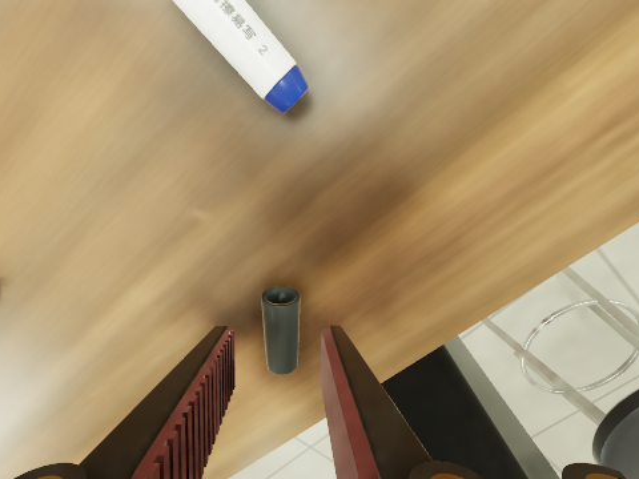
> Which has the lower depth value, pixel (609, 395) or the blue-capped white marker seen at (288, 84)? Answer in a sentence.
From the camera's viewpoint, the closer of pixel (609, 395) and the blue-capped white marker seen at (288, 84) is the blue-capped white marker seen at (288, 84).
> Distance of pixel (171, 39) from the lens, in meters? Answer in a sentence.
Pixel (171, 39) sits 0.106 meters from the camera.
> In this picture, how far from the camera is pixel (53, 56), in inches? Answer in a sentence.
From the viewpoint of this photo, pixel (53, 56) is 4.1 inches away.
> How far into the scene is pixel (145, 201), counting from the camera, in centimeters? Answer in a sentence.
The estimated depth of pixel (145, 201) from the camera is 12.7 centimeters.
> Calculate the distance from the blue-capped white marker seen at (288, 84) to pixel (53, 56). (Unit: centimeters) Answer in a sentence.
Between the blue-capped white marker seen at (288, 84) and pixel (53, 56), the distance is 8.3 centimeters.
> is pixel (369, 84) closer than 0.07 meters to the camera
no
